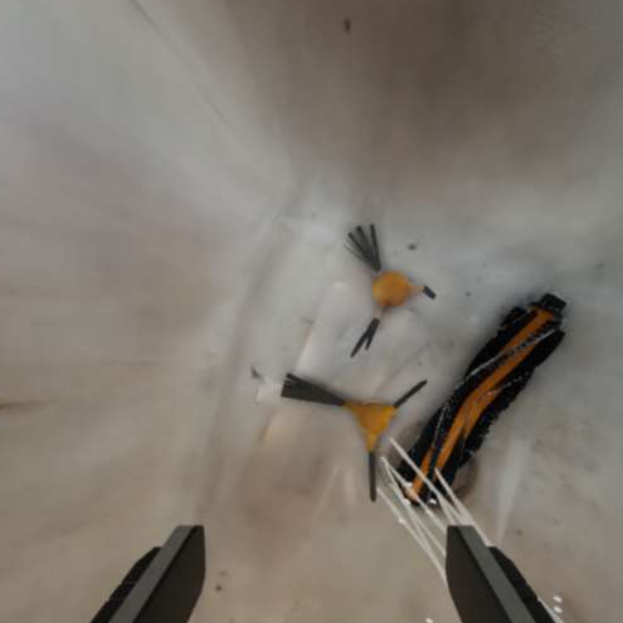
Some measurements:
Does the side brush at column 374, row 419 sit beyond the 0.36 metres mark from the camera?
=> no
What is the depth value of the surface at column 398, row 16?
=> Estimated at 0.11 metres.
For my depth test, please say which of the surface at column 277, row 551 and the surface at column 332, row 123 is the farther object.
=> It would be the surface at column 277, row 551.
